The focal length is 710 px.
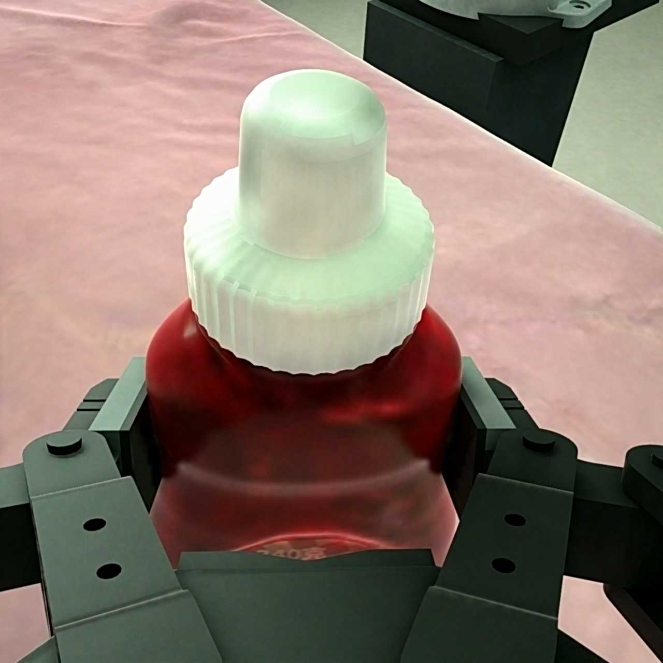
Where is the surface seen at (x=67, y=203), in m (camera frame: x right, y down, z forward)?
(-0.144, -0.070, 0.385)

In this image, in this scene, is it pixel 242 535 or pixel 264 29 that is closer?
pixel 242 535

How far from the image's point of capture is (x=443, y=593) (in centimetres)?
6.7

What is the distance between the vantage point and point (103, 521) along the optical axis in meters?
0.081

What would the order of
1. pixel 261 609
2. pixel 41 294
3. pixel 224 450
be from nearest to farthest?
1. pixel 261 609
2. pixel 224 450
3. pixel 41 294

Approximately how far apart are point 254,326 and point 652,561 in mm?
69

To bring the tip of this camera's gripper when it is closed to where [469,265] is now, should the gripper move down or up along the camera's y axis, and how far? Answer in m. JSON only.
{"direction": "up", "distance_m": 0.049}

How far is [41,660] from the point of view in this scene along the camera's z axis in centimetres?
6.9

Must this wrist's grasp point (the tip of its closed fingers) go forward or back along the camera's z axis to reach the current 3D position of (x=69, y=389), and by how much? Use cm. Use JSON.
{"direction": "forward", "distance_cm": 14.6}

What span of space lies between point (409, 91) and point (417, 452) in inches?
15.99

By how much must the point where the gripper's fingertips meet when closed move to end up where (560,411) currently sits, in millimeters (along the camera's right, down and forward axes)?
(104, 19, 149)

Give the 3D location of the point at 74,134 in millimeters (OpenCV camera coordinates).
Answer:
(-157, -121, 433)

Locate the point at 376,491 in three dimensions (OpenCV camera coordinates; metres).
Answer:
(0.009, 0.031, 0.135)

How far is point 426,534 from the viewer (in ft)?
0.501

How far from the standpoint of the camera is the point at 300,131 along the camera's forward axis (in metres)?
0.088

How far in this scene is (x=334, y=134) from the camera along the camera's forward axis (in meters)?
0.089

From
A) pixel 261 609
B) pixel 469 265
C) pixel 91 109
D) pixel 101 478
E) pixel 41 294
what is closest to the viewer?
pixel 261 609

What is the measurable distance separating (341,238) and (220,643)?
0.053 meters

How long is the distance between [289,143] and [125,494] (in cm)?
4.8

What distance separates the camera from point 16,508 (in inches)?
3.99

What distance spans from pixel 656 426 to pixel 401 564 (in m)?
0.249

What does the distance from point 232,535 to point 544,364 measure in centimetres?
21.6

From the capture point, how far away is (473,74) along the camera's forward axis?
55.5cm

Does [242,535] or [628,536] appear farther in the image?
[242,535]

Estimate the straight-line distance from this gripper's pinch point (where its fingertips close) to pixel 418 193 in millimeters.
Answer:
279

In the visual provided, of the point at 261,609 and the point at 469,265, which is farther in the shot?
the point at 469,265

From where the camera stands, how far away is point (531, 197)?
1.334ft
